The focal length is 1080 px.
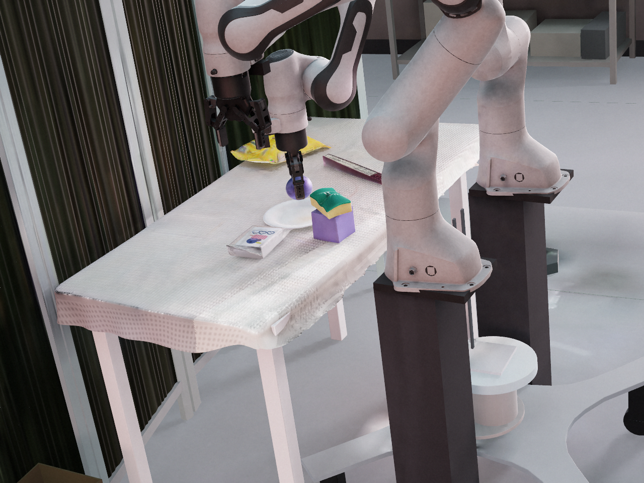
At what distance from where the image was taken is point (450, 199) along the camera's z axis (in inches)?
119.61

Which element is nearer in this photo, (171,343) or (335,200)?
(171,343)

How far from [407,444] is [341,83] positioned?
0.811 meters

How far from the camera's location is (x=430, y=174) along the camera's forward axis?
6.976 ft

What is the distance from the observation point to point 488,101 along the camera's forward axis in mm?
2504

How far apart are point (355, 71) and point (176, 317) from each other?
0.676 metres

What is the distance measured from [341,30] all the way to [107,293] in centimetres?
77.3

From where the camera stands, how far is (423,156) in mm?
2135

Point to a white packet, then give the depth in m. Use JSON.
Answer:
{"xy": [243, 247], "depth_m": 2.421}

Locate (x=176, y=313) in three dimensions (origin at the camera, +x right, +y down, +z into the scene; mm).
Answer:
(-301, 149, 2233)

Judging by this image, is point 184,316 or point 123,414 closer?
point 184,316

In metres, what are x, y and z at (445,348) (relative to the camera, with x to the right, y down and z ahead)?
(0.258, 0.224, 2.246)

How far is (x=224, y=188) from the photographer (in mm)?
2836

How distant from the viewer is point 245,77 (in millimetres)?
2123

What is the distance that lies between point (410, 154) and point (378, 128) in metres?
0.164

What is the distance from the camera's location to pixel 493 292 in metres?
2.703

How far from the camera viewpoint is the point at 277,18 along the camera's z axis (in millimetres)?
1939

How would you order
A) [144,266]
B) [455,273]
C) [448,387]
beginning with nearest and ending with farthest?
[455,273] → [448,387] → [144,266]
